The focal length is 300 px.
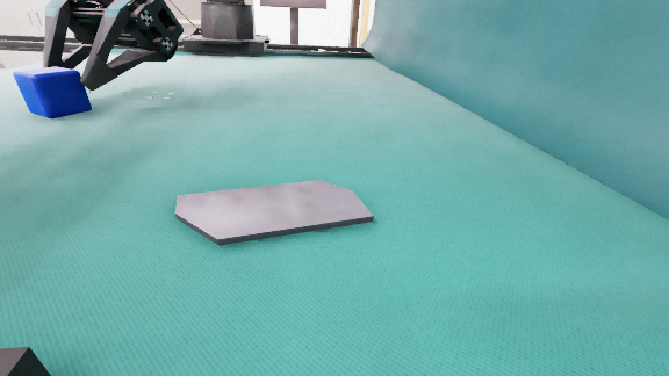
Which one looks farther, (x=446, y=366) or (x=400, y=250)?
(x=400, y=250)

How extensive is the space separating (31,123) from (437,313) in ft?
1.206

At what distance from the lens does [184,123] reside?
28.6 centimetres

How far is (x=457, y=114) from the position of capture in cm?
36.7

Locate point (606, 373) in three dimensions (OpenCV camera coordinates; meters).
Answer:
(0.075, 0.051, 0.087)

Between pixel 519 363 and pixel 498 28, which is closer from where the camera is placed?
pixel 519 363

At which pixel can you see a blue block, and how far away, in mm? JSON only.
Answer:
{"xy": [67, 99], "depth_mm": 282}

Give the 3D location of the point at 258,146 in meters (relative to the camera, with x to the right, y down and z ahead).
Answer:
(-0.064, -0.034, 0.246)

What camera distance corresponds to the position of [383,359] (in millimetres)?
94

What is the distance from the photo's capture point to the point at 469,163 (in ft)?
0.793

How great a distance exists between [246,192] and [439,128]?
0.223 metres

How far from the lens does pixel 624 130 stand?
8.66 inches

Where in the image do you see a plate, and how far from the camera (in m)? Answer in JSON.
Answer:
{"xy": [293, 215], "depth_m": 0.157}

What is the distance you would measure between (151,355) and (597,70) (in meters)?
0.343

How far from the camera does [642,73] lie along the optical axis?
22.0 cm

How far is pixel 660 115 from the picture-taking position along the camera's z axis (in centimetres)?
20.5

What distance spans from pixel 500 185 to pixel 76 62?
44.7 centimetres

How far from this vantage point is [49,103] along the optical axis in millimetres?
269

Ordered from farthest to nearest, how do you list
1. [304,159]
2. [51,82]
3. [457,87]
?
[457,87] > [51,82] > [304,159]
